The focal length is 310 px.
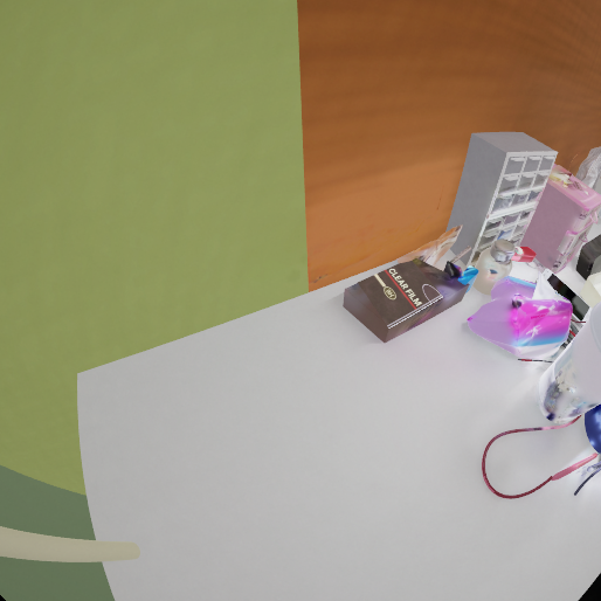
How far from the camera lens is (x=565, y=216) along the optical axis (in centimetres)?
39.9

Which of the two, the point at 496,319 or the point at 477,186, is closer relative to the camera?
the point at 496,319

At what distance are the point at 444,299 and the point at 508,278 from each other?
104 millimetres

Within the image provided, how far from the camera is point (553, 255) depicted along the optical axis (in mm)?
454

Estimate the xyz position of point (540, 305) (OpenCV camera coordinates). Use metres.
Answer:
(0.325, 0.015, 0.326)

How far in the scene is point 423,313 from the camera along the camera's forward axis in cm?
40.1

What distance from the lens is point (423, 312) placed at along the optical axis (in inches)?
15.67

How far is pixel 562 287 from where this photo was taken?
0.433 metres

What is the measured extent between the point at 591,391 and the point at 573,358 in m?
0.047

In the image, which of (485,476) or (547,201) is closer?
(485,476)

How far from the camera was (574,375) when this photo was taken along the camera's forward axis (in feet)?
0.808

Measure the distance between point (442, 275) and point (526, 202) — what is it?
0.767 ft

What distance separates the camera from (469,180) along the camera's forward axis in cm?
41.6

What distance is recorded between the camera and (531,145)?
1.175ft

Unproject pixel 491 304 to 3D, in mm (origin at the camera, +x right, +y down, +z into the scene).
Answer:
(265, 10, 368)

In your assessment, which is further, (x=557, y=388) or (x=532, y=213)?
(x=532, y=213)

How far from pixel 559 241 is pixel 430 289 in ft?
1.060
